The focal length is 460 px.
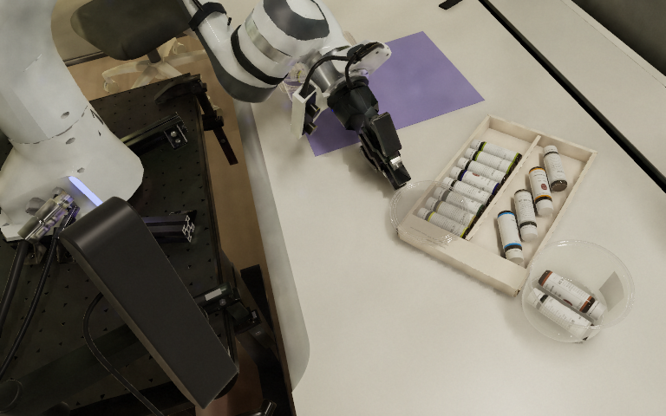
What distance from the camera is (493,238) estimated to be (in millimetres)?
668

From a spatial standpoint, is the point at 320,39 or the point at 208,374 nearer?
the point at 208,374

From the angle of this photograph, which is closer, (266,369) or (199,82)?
(199,82)

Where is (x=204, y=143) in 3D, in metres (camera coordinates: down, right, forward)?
(-0.121, -0.241, 0.870)

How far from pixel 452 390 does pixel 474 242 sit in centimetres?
21.4

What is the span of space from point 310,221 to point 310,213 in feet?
0.050

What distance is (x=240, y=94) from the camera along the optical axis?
28.11 inches

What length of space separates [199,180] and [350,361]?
0.390 meters

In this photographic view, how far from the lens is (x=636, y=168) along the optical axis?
2.343 ft

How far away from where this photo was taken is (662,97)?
2.615 ft

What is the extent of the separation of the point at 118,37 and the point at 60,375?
1671 mm

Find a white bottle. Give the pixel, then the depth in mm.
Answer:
(477,198), 691 mm

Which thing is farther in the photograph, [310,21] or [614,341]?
[310,21]

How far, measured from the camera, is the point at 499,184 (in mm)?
698

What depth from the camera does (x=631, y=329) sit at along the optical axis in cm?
56.8

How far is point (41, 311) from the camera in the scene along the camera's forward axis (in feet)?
2.140

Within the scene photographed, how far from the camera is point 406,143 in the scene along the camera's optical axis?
0.810m

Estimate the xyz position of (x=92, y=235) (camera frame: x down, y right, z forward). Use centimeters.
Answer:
(1.5, -13.0, 25.1)
